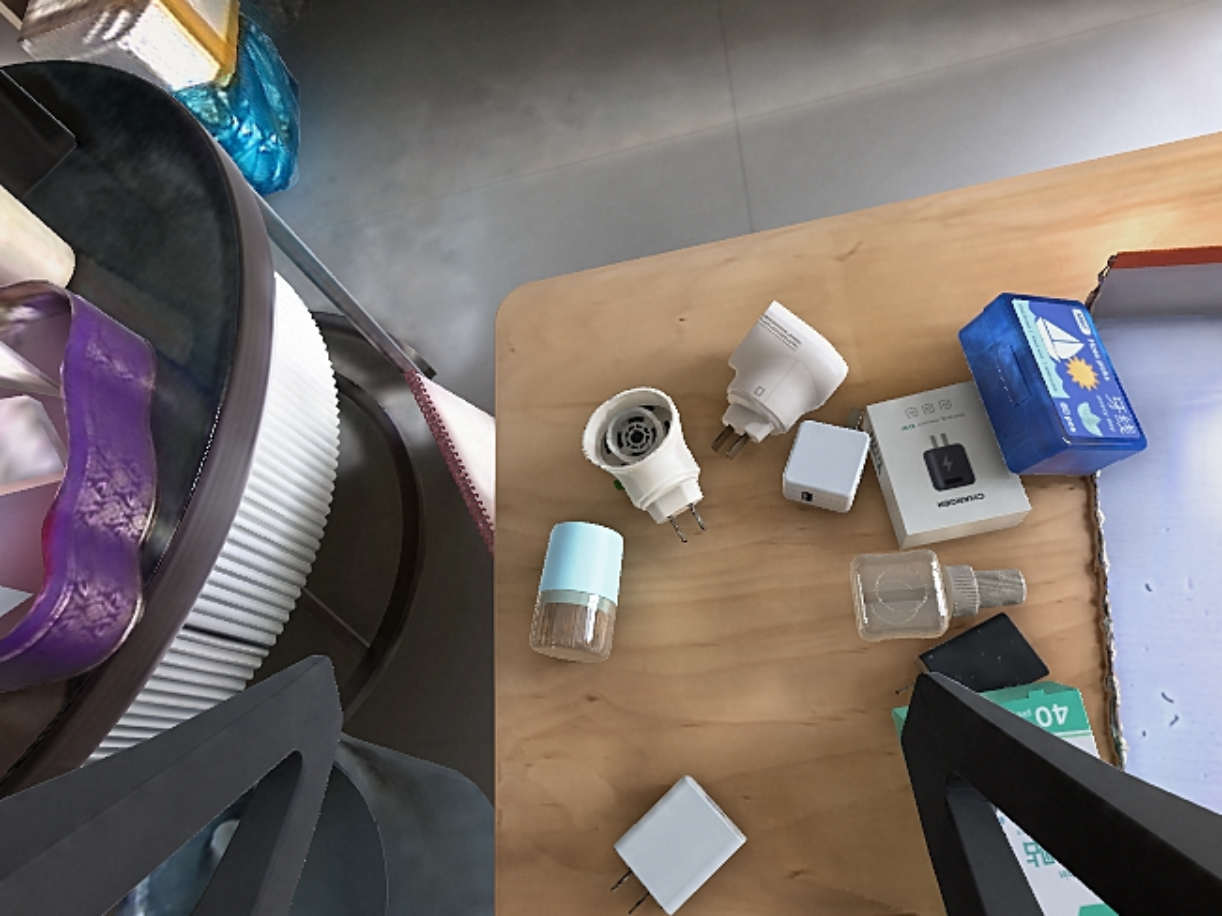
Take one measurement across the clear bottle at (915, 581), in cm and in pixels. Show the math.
Physical span ≈ 4.1 cm
Edges: (913, 550), (919, 637)
Span in pixels = sqrt((919 - 913)^2 + (637 - 550)^2) = 87 px
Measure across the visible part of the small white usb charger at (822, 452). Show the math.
Physical span ≈ 3.6 cm
Edges: (794, 444), (863, 465)
Span in pixels = sqrt((863 - 794)^2 + (465 - 444)^2) = 72 px
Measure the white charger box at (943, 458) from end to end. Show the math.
Physical span ≈ 7.5 cm
Edges: (923, 392), (967, 534)
Span in pixels = sqrt((967 - 923)^2 + (534 - 392)^2) = 149 px
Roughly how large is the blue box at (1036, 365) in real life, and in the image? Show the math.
Physical span ≈ 9.6 cm
Edges: (1003, 292), (1086, 474)
Span in pixels = sqrt((1086 - 1003)^2 + (474 - 292)^2) = 200 px
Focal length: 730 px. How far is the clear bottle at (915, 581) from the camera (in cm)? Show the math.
Depth = focal length * physical span / span in pixels = 730 * 4.1 / 87 = 34.4 cm
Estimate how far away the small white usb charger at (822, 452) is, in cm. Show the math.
Depth = focal length * physical span / span in pixels = 730 * 3.6 / 72 = 36.5 cm
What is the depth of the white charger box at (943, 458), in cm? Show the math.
Depth = focal length * physical span / span in pixels = 730 * 7.5 / 149 = 36.7 cm
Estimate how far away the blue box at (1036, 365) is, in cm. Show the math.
Depth = focal length * physical span / span in pixels = 730 * 9.6 / 200 = 35.0 cm
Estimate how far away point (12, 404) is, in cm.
41.8
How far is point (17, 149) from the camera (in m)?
0.56
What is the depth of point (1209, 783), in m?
0.31
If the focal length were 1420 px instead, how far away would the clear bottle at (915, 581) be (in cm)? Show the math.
Depth = focal length * physical span / span in pixels = 1420 * 4.1 / 87 = 66.9 cm
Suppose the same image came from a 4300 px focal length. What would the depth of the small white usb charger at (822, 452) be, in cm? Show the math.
Depth = focal length * physical span / span in pixels = 4300 * 3.6 / 72 = 215.0 cm
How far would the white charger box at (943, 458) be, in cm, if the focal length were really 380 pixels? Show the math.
Depth = focal length * physical span / span in pixels = 380 * 7.5 / 149 = 19.1 cm
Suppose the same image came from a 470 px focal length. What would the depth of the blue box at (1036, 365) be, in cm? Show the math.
Depth = focal length * physical span / span in pixels = 470 * 9.6 / 200 = 22.6 cm
